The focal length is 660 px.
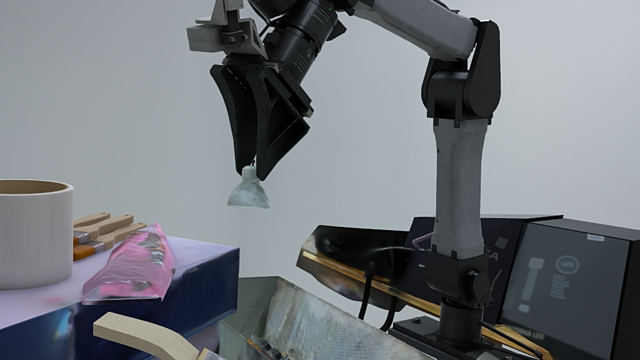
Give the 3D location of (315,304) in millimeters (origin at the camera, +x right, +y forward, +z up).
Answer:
(-5, 805, -152)

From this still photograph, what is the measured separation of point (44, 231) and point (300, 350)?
40.9 centimetres

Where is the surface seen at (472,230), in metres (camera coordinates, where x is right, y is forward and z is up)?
(0.215, 0.923, -0.071)

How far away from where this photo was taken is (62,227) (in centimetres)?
51.0

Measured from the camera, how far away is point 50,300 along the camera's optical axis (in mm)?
470

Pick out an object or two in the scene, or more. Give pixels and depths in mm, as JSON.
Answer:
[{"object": "small paint brush", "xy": [79, 235], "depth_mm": 600}, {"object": "pink pouch", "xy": [140, 275], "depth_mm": 503}, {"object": "black rack", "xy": [270, 352], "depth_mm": 604}]

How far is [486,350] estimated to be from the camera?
3.098 ft

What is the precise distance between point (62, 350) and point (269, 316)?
1.478 ft

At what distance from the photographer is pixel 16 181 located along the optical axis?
552mm

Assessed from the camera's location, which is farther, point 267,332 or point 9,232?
point 267,332

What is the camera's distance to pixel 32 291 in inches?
19.24

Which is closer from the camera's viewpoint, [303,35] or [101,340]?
[101,340]

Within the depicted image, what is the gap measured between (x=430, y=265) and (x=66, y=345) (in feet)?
1.963

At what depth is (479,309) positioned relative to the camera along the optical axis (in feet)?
3.119

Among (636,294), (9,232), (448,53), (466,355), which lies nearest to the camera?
(9,232)

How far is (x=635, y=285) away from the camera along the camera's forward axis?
41.00 inches

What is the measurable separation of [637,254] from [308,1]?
0.670 metres

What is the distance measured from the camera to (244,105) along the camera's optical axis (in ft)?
2.383
